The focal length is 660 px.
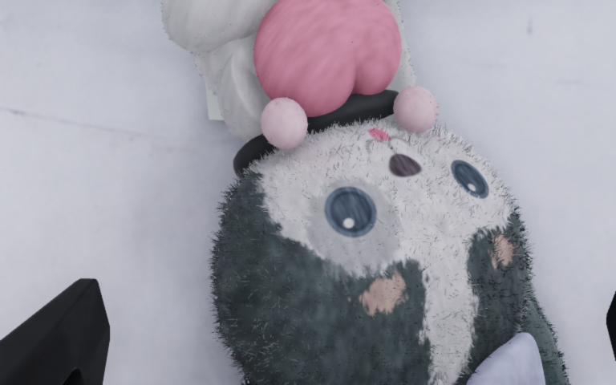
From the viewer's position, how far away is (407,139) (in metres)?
0.126

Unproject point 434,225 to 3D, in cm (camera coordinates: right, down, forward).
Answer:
(2.2, 0.6, 11.4)

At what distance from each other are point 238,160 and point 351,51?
0.033 m

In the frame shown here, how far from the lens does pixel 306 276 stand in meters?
0.109

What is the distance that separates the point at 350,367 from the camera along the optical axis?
0.111 m

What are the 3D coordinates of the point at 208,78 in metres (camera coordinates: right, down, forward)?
(-0.020, -0.023, 0.132)

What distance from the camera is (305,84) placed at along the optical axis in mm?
117

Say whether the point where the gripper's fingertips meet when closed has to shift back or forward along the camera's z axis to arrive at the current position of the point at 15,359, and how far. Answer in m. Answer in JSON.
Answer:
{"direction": "back", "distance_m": 0.030}

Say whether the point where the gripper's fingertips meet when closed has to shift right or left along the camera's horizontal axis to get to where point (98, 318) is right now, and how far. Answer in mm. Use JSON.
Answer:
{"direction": "left", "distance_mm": 44}

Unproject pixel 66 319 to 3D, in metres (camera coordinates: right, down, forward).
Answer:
(-0.035, 0.019, 0.096)

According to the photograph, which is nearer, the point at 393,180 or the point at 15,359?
the point at 15,359

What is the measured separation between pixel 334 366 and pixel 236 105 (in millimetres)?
51

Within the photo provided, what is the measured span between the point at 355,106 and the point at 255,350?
49 mm

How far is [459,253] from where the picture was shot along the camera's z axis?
115 millimetres

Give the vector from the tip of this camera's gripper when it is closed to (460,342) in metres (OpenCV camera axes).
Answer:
(0.018, 0.008, 0.002)

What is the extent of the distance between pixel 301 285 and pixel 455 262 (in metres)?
0.027

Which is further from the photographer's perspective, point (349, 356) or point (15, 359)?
point (349, 356)

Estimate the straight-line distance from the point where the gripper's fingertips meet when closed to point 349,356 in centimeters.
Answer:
1.0

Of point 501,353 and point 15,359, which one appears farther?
point 501,353

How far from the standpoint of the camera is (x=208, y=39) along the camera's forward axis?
12.2cm

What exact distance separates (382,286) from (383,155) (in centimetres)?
2.4

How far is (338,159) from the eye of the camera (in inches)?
4.50

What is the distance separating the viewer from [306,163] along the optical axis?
11.7 cm

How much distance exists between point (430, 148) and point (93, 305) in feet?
0.219

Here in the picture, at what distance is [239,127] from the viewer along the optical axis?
0.128 meters
